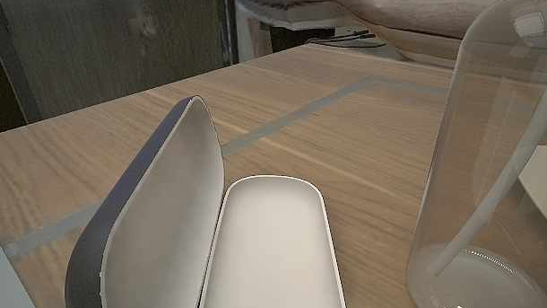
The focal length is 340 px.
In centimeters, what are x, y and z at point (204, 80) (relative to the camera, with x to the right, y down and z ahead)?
(-10.4, -10.9, 51.8)

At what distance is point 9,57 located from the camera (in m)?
1.36

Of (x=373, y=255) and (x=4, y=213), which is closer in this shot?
(x=373, y=255)

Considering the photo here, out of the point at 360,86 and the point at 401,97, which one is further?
the point at 360,86

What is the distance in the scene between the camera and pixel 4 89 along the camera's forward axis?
135.1cm

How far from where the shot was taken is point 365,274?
0.20 m

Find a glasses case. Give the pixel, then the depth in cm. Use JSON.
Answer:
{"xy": [125, 272], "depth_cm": 13.3}

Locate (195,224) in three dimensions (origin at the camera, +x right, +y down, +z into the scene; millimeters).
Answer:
(-45, 41, 200)

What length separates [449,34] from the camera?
503 millimetres

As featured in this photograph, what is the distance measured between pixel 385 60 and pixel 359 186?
384 mm

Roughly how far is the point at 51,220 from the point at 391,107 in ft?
1.17

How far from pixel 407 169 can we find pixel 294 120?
138mm

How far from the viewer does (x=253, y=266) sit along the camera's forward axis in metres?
0.20

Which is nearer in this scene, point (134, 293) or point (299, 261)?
point (134, 293)

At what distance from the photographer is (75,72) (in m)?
1.58

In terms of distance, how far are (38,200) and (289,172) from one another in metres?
0.20

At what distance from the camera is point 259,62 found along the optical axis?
59.7 centimetres

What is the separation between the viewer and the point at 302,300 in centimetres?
17.9
